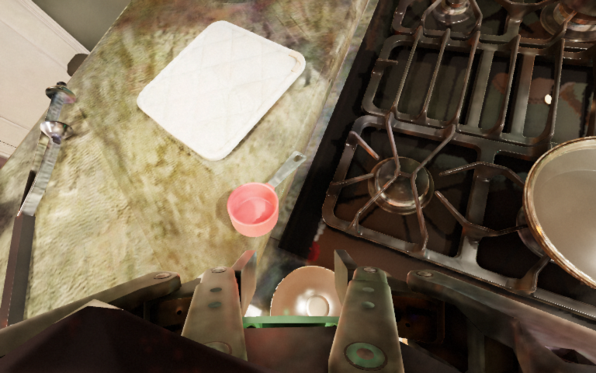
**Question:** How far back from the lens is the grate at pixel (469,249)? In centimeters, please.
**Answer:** around 36 centimeters

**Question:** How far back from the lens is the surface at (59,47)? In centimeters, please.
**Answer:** around 127 centimeters

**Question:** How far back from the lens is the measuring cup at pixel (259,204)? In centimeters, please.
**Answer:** around 29 centimeters

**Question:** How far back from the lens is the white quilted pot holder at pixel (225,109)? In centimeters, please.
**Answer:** around 35 centimeters

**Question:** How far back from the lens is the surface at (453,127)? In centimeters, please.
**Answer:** around 40 centimeters

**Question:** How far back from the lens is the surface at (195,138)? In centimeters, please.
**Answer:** around 34 centimeters

